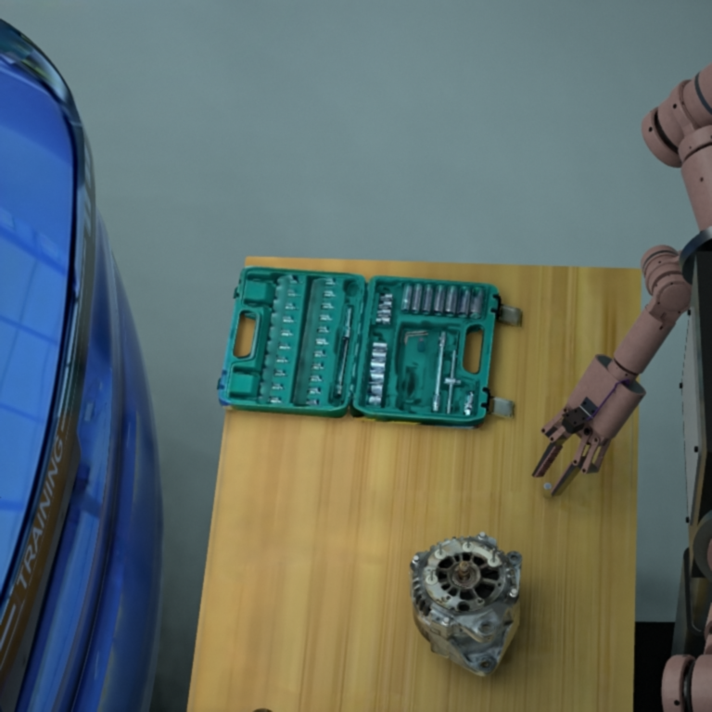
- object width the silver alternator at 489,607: 0.15 m
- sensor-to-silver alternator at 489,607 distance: 3.45 m
